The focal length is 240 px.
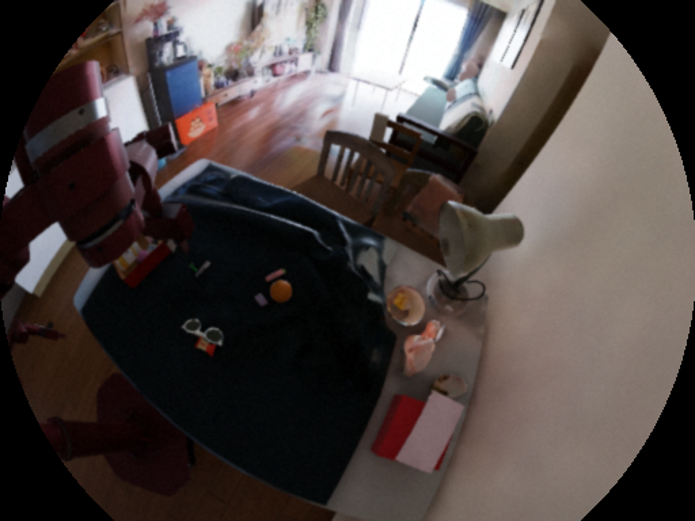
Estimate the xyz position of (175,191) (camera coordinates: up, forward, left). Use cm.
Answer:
(25.0, 69.8, 62.6)

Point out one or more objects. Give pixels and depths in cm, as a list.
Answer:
- chair [326,194]: 116.5 cm
- dark cloth [291,384]: 47.9 cm
- desk lamp [463,257]: 41.1 cm

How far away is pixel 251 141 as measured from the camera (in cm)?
204.0

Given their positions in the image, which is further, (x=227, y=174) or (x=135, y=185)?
(x=227, y=174)

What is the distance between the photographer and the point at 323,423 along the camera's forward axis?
442 mm

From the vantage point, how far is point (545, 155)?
61.6cm

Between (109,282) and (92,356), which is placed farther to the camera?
(92,356)

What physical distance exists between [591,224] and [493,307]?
1.356 ft

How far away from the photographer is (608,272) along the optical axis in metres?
0.263

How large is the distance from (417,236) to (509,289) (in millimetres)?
566

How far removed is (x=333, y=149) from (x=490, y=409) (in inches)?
89.32

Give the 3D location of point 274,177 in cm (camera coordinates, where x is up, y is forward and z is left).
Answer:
(67.6, 181.1, 58.8)

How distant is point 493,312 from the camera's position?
0.659 meters

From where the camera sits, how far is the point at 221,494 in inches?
26.41

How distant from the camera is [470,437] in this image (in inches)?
17.18

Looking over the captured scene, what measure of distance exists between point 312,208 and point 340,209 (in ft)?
1.438

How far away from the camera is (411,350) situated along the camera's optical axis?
0.494 metres

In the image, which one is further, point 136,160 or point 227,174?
point 227,174
